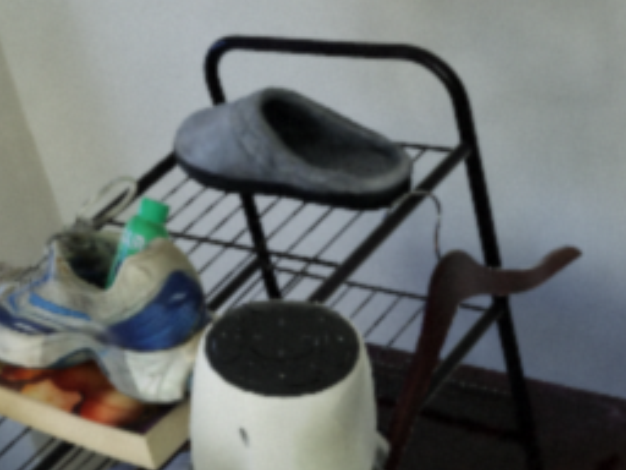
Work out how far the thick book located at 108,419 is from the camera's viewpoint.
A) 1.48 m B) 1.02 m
B
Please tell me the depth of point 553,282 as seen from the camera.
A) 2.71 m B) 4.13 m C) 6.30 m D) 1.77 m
D
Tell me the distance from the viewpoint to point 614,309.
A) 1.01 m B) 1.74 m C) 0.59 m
B
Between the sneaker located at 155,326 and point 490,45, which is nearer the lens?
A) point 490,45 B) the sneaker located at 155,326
B
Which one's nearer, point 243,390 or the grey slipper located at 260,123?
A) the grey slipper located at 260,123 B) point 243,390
B
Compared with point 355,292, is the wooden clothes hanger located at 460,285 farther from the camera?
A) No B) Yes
A
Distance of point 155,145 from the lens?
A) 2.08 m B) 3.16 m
A
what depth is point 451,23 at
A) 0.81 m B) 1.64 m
B
